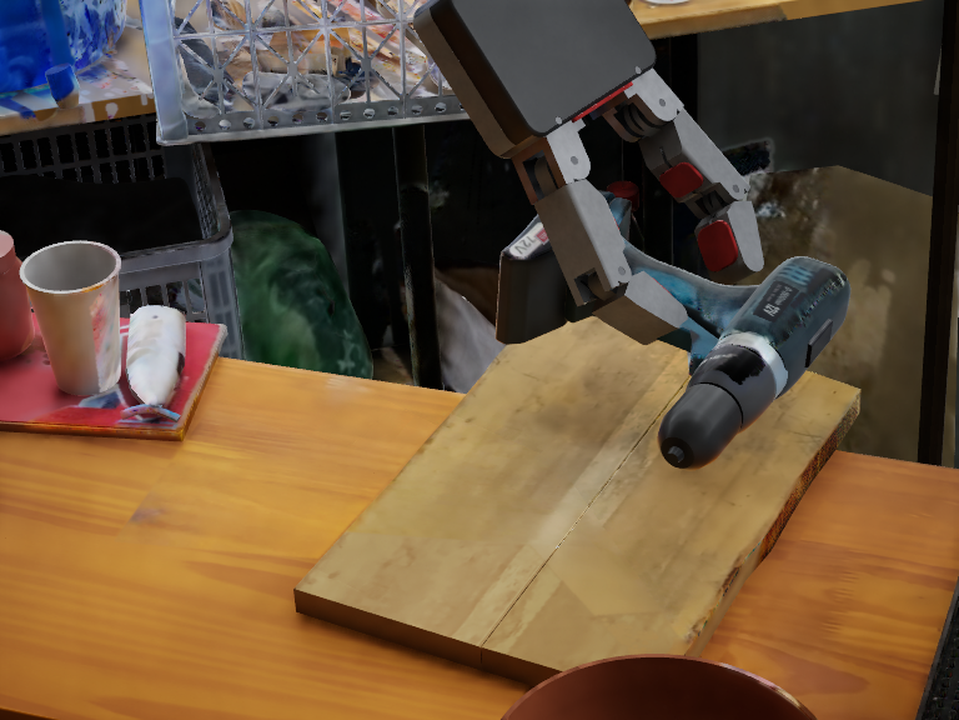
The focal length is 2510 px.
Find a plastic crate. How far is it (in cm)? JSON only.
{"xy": [385, 55], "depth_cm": 226.4}
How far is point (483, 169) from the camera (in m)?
2.489
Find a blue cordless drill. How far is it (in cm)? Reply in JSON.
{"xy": [763, 351], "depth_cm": 156.5}
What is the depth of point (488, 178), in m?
2.496
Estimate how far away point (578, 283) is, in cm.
161.5
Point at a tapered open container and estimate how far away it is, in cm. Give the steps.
Pixel: (84, 320)
Edges: (70, 241), (70, 393)
Apparent size = 393 - 241 = 152 px
Real size: about 10.7 cm
Distance = focal length * real size / apparent size = 2510 * 10.7 / 152 = 176.7 cm
